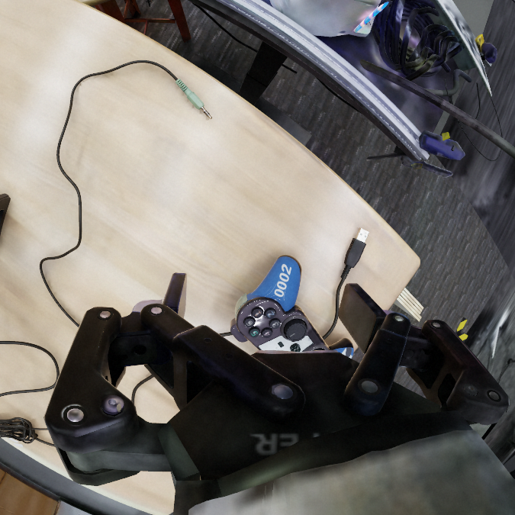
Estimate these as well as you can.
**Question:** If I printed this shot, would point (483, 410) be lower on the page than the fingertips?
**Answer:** Yes

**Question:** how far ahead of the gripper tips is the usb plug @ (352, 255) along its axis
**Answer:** 13.0 cm

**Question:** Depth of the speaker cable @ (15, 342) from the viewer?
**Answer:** 27.7 cm

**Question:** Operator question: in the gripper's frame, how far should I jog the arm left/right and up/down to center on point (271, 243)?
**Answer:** Right 2.9 cm / down 2.1 cm

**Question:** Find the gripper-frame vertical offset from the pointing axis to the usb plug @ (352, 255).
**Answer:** Down 3.3 cm

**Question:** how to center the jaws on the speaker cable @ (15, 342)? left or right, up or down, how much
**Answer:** Left 24.9 cm / down 11.2 cm

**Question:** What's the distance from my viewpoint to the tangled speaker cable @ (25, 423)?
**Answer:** 32.9 cm

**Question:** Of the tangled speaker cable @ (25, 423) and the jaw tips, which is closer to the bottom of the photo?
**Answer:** The tangled speaker cable @ (25, 423)

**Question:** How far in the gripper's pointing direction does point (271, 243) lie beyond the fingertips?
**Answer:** 13.5 cm

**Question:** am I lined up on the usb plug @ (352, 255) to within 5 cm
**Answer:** No

